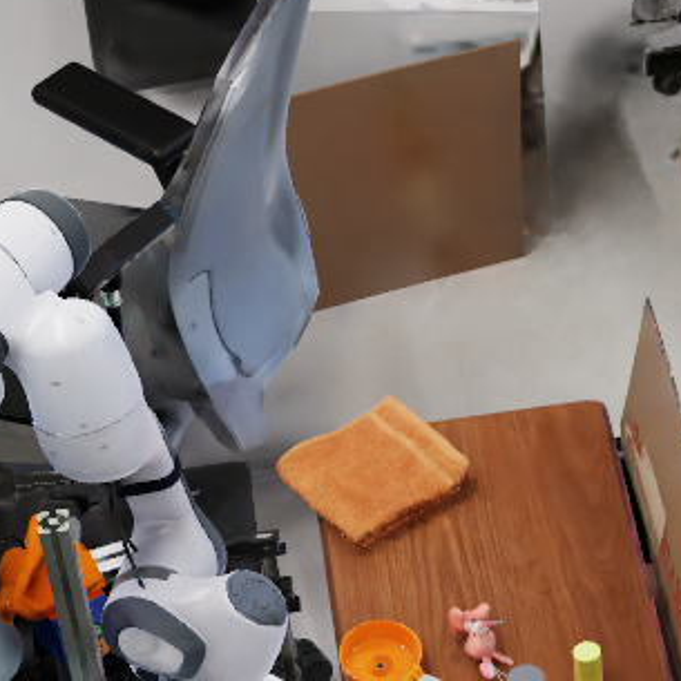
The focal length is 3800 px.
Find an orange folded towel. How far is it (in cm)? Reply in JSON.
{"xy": [331, 474], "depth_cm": 434.5}
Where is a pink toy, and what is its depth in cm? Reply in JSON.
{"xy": [470, 632], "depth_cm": 413.1}
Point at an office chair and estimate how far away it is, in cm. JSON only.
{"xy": [226, 186], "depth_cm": 467.4}
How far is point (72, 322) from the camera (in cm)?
363.0
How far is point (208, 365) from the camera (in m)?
4.81
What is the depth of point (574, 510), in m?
4.31
